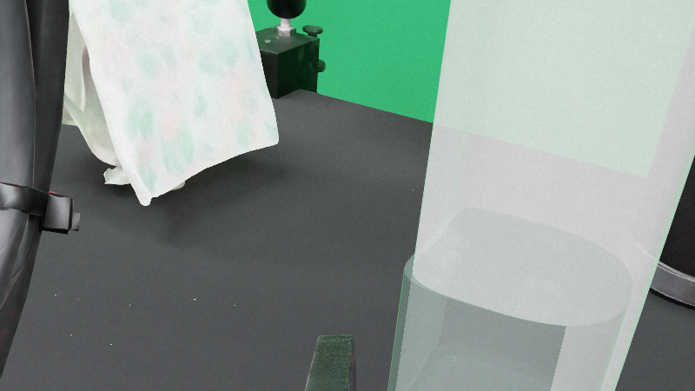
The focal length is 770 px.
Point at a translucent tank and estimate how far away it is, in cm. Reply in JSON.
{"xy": [521, 356], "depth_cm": 24.3}
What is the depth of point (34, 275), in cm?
35.8
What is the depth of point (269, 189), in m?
0.466
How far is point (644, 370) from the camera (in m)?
0.355
